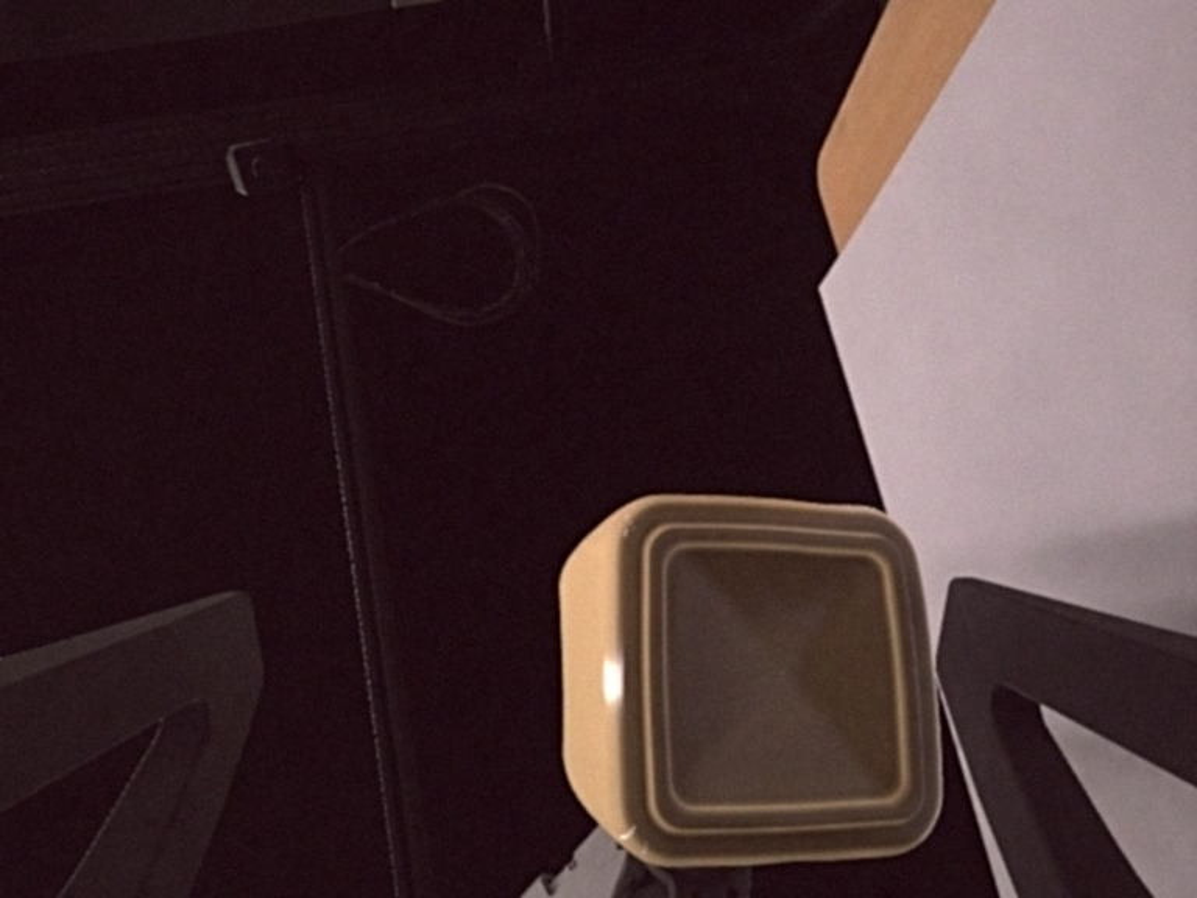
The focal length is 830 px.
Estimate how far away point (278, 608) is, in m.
1.329
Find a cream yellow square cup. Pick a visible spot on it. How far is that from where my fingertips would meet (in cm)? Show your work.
Where the fingertips would meet: at (595, 629), depth ≈ 10.8 cm
Cream yellow square cup: at (800, 741), depth ≈ 17.9 cm
Ahead = object depth − fingertip depth = 17.9 − 10.8 = 7.1 cm
Right of the fingertips ≈ 4.4 cm
Down from the fingertips ≈ 4.0 cm
Straight-line distance = √(ahead² + right² + down²) = √(7.1² + 4.4² + 4.0²) = 9.3 cm
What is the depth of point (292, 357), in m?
1.441
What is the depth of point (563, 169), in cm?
151.3
